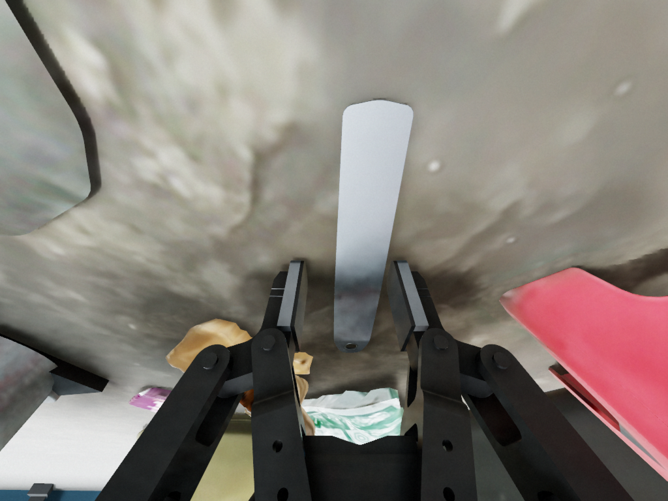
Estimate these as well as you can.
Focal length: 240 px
Q: Please tell me the depth of pixel 391,304 as seen from the camera. Tell me briefly.
A: Looks like 4.7 in.
Q: How far into the scene is pixel 208,469, counting from the camera? Tell me briefly.
A: Maybe 11.2 in.
Q: What is the depth value of the grey metal strip @ 368,193? Answer in a sentence.
A: Its depth is about 3.6 in.
Q: Does pixel 8,195 lie beyond 6.1 in of the camera?
A: No.
